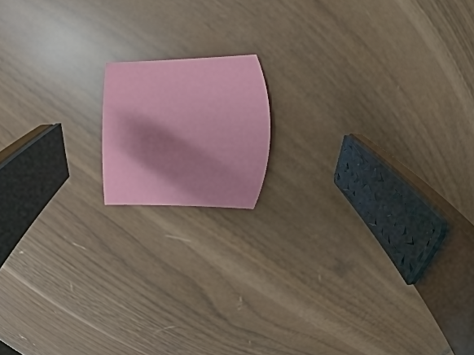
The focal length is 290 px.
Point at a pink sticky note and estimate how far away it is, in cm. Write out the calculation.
Location: (183, 115)
Endpoints: (102, 131), (270, 131)
Size in the image = 270 − 102 = 168 px
Physical size ≈ 7.8 cm
Depth = focal length × physical size ÷ size in the image = 290 × 7.8 ÷ 168 = 13.5 cm
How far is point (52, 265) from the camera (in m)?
0.17
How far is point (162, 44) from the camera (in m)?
0.12
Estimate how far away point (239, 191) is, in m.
0.14
